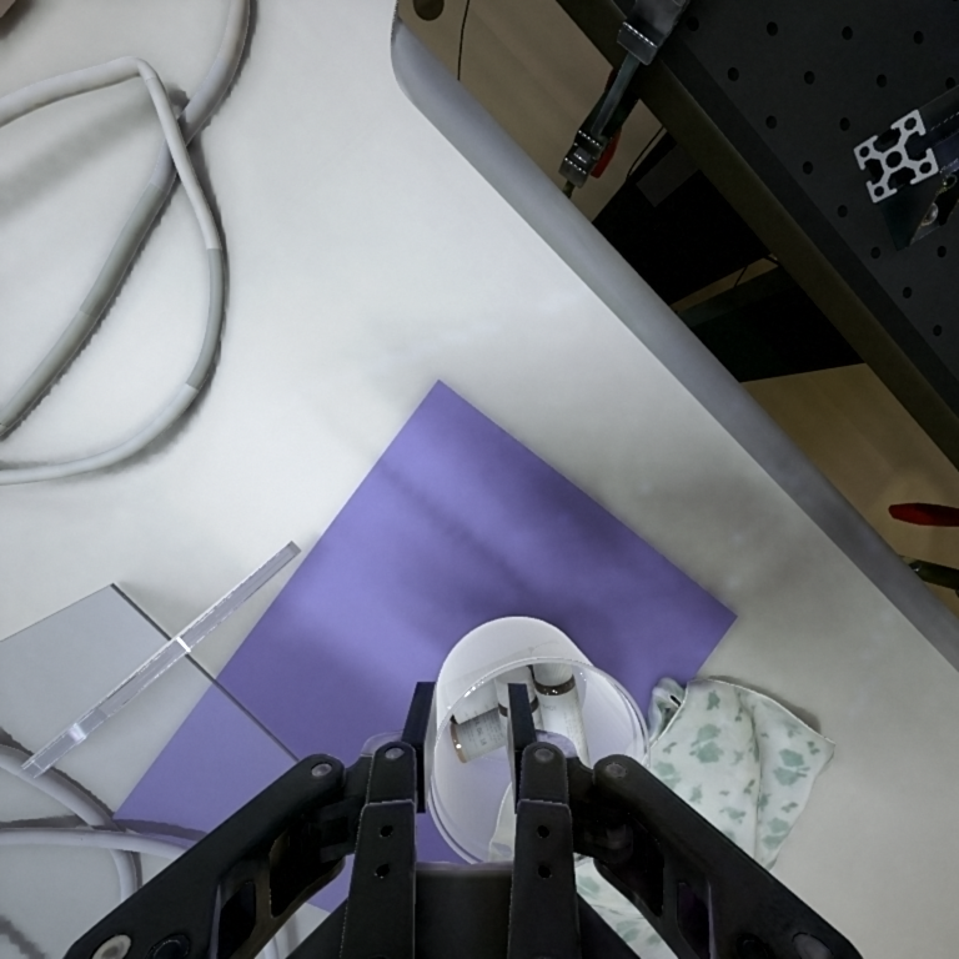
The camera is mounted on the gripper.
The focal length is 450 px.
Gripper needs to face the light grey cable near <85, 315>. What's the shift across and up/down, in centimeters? That's 20.1 cm to the left and 16.5 cm up.
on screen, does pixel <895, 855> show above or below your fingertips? In the photo, pixel <895, 855> is below the fingertips.
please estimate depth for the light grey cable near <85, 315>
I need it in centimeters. Close to 23.3 cm.
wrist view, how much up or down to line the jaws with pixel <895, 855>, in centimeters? Move 22.5 cm down.
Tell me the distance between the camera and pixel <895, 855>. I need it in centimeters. Around 35.6 cm.
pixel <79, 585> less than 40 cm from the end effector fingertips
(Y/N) Y
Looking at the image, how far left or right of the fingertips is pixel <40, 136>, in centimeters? It comes to 22.1 cm to the left.
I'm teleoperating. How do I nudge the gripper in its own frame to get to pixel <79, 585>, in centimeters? The fingertips will meet pixel <79, 585> after a gripper-frame move of 22.2 cm to the left, 2.0 cm up and 8.5 cm forward.
